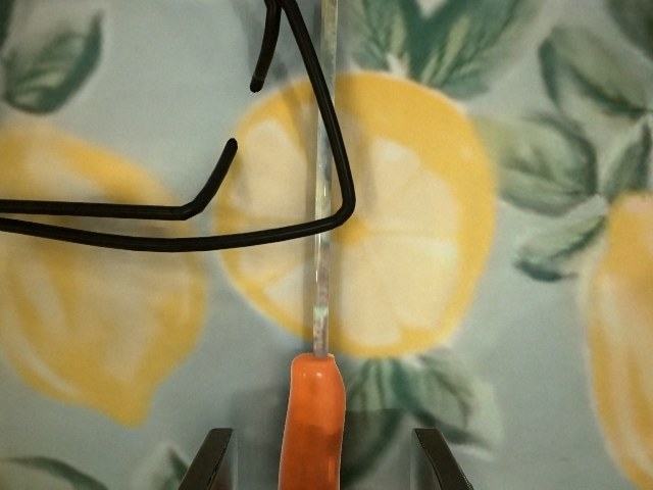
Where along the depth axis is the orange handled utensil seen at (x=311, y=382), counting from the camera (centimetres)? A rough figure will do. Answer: 10 centimetres.
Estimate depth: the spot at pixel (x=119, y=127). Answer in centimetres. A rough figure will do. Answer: 11 centimetres.
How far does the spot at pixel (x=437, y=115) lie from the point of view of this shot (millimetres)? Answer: 110 millimetres.
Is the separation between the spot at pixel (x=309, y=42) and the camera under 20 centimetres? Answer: Yes.
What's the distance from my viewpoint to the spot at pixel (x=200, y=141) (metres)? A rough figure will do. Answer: 0.11 metres.
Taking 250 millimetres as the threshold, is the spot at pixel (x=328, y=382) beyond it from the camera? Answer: No.
